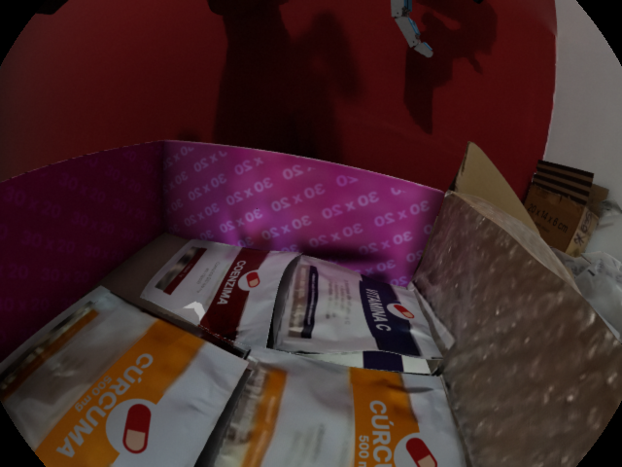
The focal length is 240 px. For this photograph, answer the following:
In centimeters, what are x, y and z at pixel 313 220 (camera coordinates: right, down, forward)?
(0.2, -0.9, 16.5)

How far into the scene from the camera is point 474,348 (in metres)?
0.08

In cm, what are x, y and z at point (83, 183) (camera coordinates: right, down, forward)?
(-12.8, -2.8, 9.2)

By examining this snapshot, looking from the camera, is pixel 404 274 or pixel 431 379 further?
pixel 404 274

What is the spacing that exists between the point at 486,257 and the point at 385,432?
0.08 m

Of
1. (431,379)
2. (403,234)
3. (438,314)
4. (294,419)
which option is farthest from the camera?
(403,234)

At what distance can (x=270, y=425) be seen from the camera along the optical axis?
6.0 cm

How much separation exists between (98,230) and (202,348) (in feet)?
0.36

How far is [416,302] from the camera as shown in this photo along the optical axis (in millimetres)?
146

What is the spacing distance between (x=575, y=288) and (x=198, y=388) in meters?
0.22

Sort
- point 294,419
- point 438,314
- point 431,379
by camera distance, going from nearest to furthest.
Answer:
point 294,419 → point 431,379 → point 438,314

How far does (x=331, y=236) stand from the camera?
16.7 centimetres

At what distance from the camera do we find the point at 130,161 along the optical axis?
0.13 metres

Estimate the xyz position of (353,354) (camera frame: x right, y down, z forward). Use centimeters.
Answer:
(2.1, 6.0, 11.0)

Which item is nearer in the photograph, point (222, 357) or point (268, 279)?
point (222, 357)

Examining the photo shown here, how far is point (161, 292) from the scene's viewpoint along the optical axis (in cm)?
12.4

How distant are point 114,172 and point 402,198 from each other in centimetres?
18.8

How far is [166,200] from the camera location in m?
0.18

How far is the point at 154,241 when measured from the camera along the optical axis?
6.85 inches

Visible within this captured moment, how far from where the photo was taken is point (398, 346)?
10.0 cm

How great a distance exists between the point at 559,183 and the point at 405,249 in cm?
52.7

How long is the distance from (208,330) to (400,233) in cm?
13.3

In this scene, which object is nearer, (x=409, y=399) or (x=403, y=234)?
(x=409, y=399)
